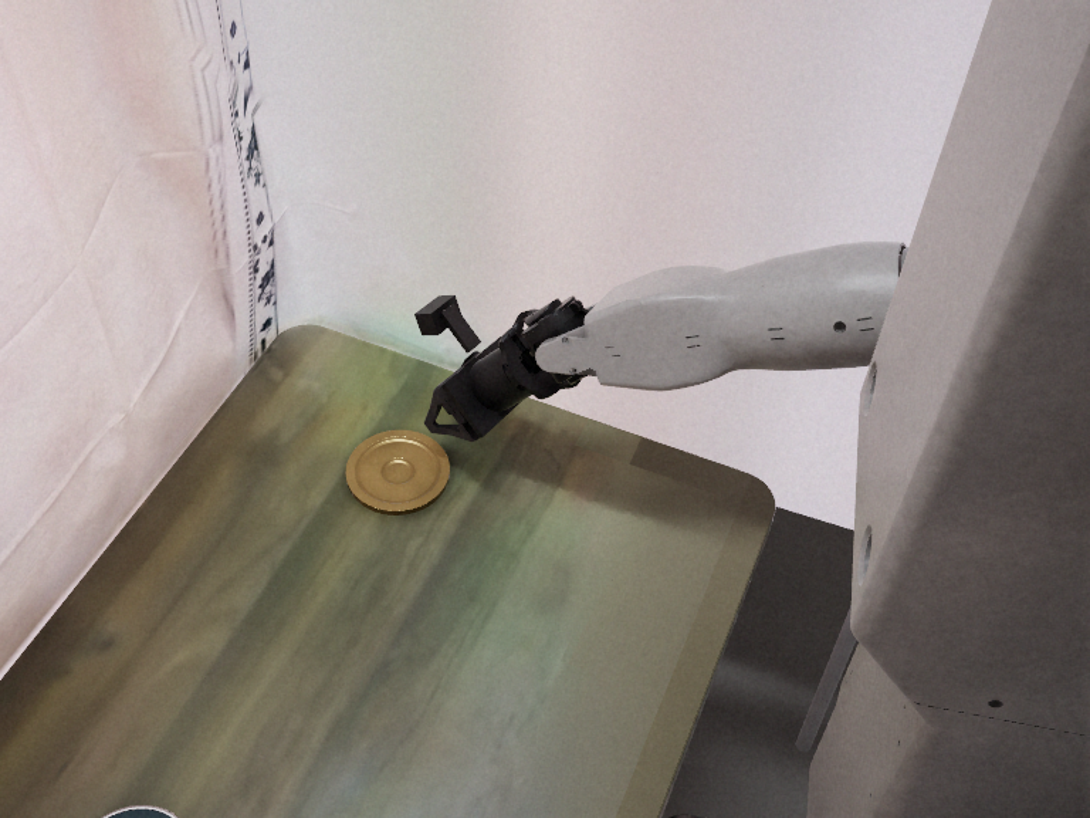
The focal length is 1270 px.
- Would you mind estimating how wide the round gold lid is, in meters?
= 0.11
